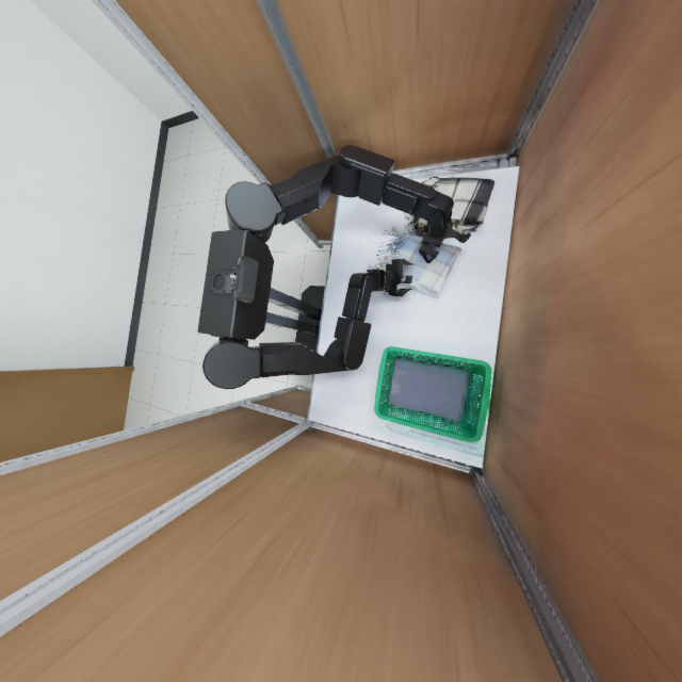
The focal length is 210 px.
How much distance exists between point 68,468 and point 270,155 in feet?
4.400

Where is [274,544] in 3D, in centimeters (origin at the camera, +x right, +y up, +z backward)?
(-13.4, -41.0, -43.0)

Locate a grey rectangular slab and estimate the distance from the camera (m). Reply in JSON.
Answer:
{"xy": [435, 386], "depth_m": 0.782}

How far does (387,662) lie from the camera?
0.288 m

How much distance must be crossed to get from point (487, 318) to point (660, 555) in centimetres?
66.3

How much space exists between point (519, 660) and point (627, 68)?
0.942 metres

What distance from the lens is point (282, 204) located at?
0.571 m

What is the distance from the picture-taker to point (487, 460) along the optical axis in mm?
731

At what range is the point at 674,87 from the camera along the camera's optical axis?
0.276m

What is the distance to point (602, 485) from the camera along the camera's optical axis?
1.003 ft

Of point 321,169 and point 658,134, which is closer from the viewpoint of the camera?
point 658,134

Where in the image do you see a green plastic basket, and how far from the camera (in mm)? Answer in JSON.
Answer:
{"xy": [466, 426], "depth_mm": 742}

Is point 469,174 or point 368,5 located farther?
point 469,174

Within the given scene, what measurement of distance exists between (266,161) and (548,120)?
1077 millimetres

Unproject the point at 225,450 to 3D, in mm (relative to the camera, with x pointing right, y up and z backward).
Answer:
(-399, -377, -735)

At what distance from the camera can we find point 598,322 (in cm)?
34.8

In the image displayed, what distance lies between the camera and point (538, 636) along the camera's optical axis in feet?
1.113

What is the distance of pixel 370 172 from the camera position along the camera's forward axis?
2.060 ft

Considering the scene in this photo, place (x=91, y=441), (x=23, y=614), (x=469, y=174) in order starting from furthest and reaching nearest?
(x=469, y=174) → (x=91, y=441) → (x=23, y=614)
